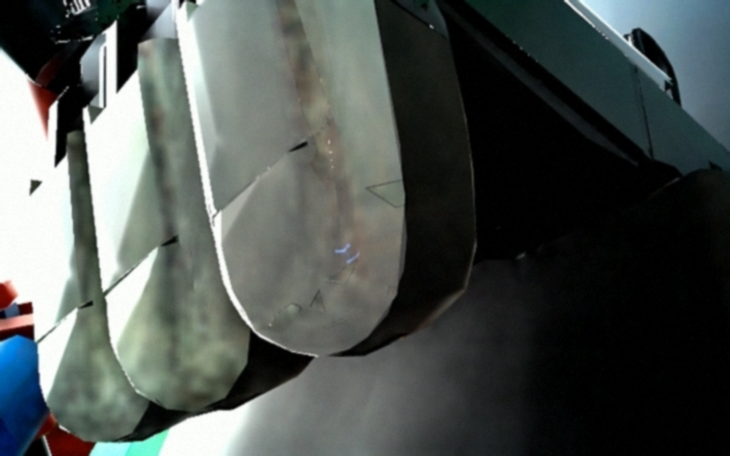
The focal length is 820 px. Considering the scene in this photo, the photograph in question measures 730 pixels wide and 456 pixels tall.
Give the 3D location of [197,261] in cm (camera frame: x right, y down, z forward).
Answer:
(-1.3, 0.3, 6.7)

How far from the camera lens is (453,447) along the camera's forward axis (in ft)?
0.256

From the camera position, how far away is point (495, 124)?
0.265 feet

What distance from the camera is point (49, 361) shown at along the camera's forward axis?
0.086m

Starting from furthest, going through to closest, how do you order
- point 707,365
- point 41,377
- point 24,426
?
point 24,426, point 41,377, point 707,365

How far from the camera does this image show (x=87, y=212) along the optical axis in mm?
85

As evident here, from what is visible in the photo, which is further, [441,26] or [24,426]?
[24,426]

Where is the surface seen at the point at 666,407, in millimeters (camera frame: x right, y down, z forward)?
(23, 14, 64)

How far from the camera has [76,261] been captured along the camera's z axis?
0.084 m

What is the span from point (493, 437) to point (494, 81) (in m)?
0.033

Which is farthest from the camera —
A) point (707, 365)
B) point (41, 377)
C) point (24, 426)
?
point (24, 426)

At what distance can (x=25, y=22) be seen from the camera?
0.407 ft

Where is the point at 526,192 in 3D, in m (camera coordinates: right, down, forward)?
(0.017, -0.004, 0.088)

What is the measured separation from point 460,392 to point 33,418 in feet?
0.374

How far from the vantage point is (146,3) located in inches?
3.67

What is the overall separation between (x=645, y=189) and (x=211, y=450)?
7.3 centimetres

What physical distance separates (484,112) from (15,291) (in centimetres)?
15.0

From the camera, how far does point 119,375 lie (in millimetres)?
80

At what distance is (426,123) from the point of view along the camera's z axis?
0.204 ft

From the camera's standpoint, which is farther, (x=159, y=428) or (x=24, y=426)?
(x=24, y=426)

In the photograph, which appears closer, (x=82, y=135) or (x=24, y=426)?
(x=82, y=135)

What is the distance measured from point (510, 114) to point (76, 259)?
46 millimetres
